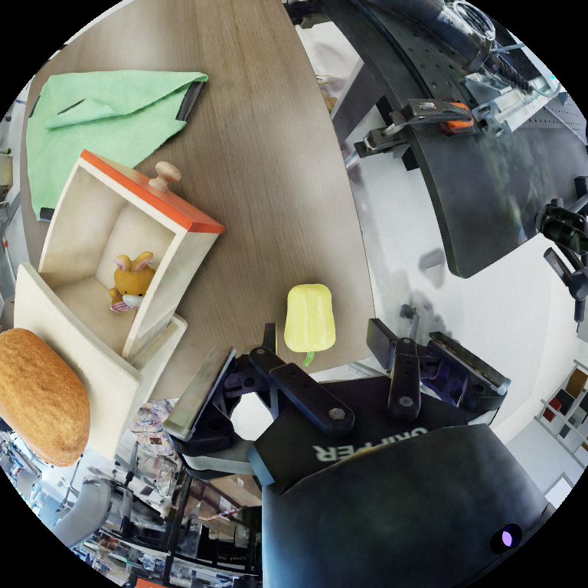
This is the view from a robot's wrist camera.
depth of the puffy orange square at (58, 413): 7.5 centimeters
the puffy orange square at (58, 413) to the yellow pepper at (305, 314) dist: 19.7 centimeters
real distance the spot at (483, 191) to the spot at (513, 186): 7.3 centimeters
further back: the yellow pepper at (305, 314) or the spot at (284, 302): the spot at (284, 302)
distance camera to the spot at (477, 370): 8.1 centimeters
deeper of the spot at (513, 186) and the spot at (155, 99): the spot at (513, 186)
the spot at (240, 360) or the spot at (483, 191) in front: the spot at (240, 360)
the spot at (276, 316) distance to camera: 23.0 centimeters
